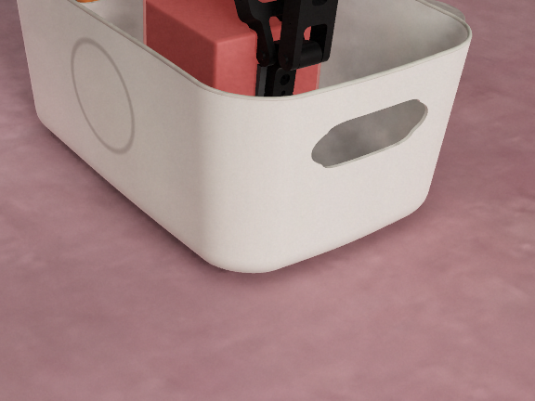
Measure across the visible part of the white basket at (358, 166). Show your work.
Physical span ~ 21.8 cm
Edge pixels: (56, 136), (443, 136)
Span in the image = 443 - 56 = 387 px
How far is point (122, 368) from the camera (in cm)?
45.9
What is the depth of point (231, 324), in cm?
49.1
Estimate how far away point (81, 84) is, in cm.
55.2
